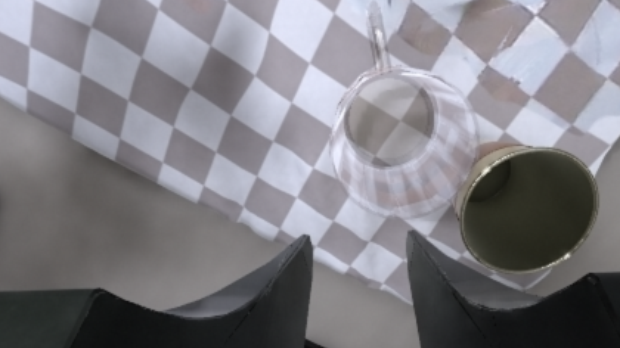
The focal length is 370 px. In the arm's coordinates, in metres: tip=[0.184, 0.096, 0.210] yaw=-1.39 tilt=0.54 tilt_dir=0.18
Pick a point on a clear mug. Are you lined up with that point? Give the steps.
Clear mug: at (422, 154)
Spot straight below the gripper: (359, 145)
Error right in the picture ≈ 0.051 m
Error up in the picture ≈ -0.006 m
Picture right, in the arm's axes = (cos(yaw), sin(yaw)) = (cos(-1.39), sin(-1.39)) = (0.180, -0.984)
Picture up, in the arm's axes = (-sin(yaw), cos(yaw)) = (0.984, 0.180)
Move = error right · picture right + error up · picture up = 0.051 · (0.180, -0.984) + (-0.006) · (0.984, 0.180) = (0.003, -0.051) m
New position = tip + move = (0.184, 0.096) + (0.003, -0.051) = (0.187, 0.045) m
Distance to move = √(0.003² + (-0.051)²) = 0.051 m
Lined up (within 0.02 m)? 0.051 ≥ 0.02, so no
